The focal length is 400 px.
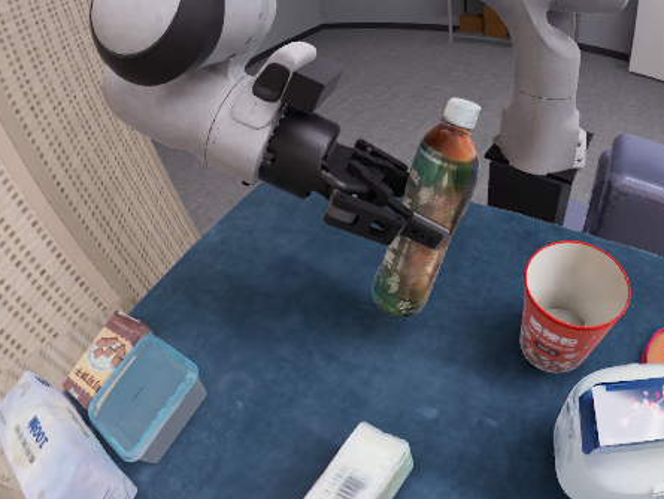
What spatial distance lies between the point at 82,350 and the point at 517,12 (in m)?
0.920

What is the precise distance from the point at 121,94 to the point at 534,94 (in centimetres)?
56.5

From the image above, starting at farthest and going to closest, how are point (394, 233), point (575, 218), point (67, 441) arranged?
point (575, 218), point (67, 441), point (394, 233)

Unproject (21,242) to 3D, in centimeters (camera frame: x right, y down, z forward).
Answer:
(-50.1, -1.5, 50.6)

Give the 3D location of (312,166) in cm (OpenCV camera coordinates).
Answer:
(-1.6, -6.6, 31.2)

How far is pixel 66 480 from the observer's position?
29.7cm

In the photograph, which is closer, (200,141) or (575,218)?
(200,141)

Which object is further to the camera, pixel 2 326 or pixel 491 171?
pixel 491 171

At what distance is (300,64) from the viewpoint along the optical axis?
28.1cm

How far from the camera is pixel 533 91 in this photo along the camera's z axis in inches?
21.04

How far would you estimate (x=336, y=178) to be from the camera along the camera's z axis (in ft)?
1.029

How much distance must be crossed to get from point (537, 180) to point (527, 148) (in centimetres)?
5.9

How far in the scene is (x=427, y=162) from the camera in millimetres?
308

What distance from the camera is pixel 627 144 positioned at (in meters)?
0.589

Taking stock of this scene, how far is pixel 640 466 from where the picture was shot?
19.2 centimetres

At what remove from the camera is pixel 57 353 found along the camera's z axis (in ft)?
1.943

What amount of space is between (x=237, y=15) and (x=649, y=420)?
390 millimetres
